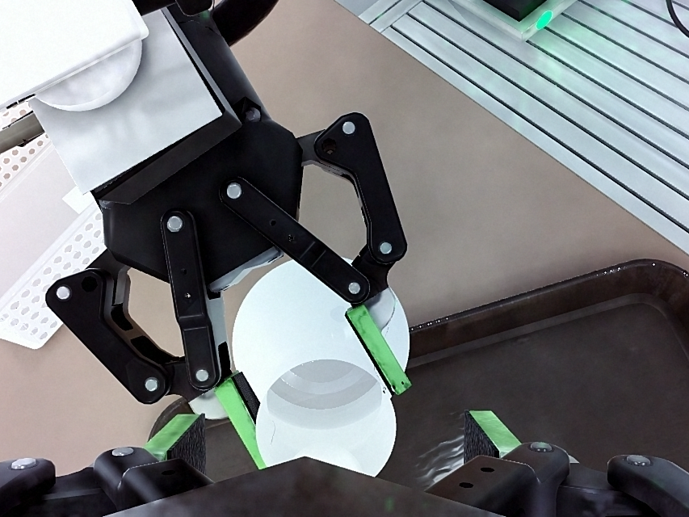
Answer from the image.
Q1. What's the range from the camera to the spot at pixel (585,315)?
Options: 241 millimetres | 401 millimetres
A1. 401 millimetres

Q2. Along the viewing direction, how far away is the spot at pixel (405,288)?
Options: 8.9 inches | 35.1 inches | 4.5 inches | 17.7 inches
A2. 17.7 inches

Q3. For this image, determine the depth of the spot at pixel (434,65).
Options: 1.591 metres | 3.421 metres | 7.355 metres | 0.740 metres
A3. 0.740 metres

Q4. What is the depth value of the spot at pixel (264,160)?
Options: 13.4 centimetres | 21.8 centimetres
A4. 21.8 centimetres

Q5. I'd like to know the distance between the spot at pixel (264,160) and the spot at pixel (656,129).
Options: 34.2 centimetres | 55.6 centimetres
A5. 55.6 centimetres

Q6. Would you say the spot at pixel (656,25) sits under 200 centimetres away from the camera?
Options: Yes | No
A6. Yes

